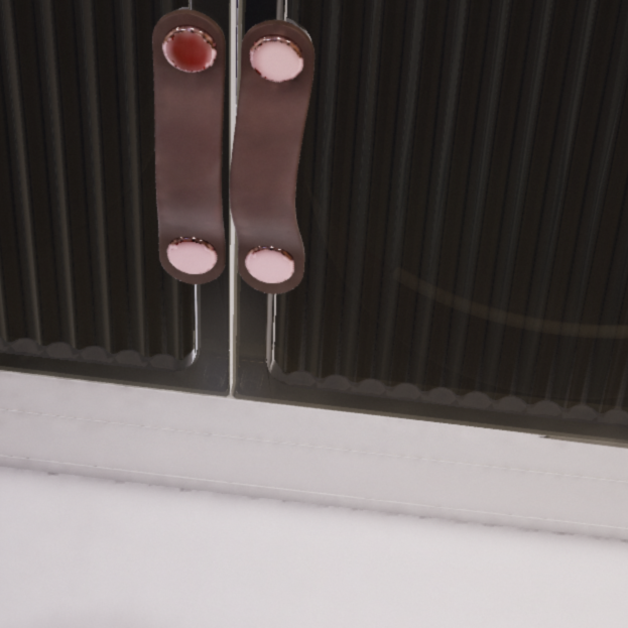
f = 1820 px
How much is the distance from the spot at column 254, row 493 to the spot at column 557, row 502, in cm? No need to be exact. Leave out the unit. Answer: 10
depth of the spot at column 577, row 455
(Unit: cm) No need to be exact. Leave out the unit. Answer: 60
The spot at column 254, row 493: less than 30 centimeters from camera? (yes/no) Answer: no
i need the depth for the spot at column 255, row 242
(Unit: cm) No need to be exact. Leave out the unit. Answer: 55
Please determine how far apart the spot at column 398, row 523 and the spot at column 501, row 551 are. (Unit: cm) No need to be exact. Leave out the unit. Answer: 4
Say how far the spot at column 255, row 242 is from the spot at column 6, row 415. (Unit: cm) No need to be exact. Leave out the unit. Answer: 13
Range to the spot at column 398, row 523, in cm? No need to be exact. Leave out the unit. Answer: 63
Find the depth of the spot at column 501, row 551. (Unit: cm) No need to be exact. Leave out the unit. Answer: 62
